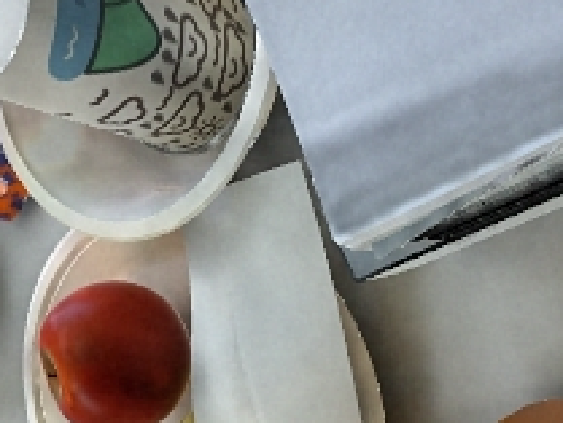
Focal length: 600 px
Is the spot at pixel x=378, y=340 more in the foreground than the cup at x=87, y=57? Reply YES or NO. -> NO.
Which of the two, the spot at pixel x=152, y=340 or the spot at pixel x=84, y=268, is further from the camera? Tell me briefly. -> The spot at pixel x=84, y=268 is further away.
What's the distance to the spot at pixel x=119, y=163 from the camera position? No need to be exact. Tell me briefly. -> 0.31 m from the camera.
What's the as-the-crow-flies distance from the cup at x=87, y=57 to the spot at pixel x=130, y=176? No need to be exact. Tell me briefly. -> It's about 0.10 m.
